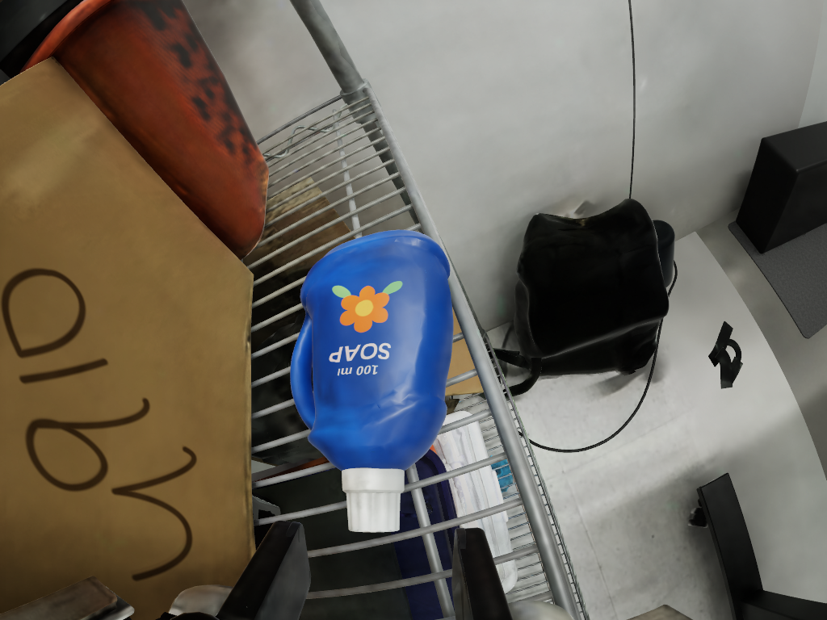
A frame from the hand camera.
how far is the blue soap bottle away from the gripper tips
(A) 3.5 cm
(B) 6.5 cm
B
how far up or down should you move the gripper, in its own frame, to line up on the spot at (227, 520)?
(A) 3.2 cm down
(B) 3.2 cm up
A
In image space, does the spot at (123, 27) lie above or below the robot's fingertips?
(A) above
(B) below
A
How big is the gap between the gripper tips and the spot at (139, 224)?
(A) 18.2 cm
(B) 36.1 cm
A
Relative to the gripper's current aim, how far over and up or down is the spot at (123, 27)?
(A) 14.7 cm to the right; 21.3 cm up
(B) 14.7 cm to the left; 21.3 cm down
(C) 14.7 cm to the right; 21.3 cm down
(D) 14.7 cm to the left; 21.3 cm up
D
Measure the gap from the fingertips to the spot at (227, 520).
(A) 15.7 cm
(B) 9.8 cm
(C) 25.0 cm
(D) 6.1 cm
B
